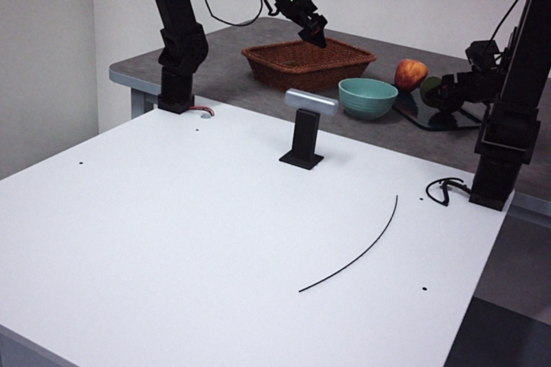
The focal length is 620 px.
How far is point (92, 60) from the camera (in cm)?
248.2
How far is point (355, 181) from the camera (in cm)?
101.0
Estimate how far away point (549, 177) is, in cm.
110.5
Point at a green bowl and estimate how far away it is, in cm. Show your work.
Position in the image: (372, 100)
Edge pixels: (339, 99), (395, 99)
Apparent span = 395 - 339 = 56 px
Real span: about 11.0 cm
Depth = focal length * real span / apparent span = 620 * 11.0 / 56 = 121.8 cm
